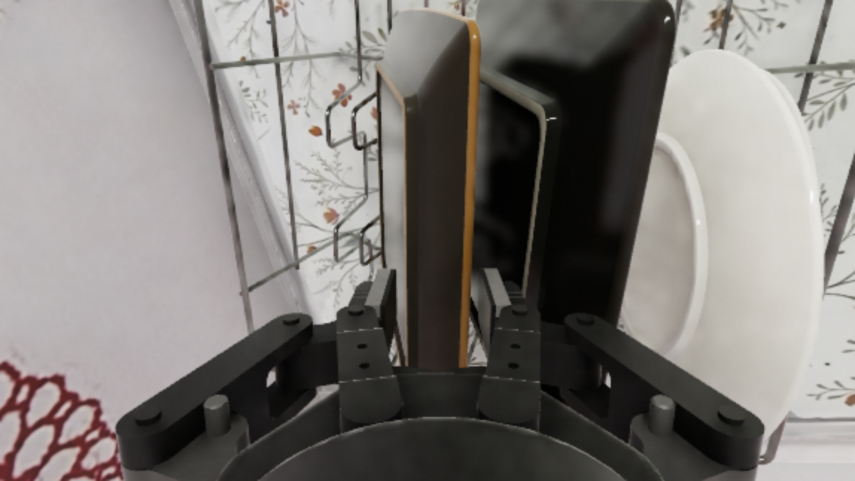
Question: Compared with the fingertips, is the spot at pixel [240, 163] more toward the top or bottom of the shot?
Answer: Top

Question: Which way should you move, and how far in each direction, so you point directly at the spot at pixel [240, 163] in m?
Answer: Left 0.176 m; up 0.011 m

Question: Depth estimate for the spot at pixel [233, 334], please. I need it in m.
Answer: Roughly 0.469 m

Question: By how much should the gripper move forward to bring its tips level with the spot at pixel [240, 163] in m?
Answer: Roughly 0.273 m

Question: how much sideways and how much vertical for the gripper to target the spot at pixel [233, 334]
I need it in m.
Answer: Left 0.187 m; down 0.144 m

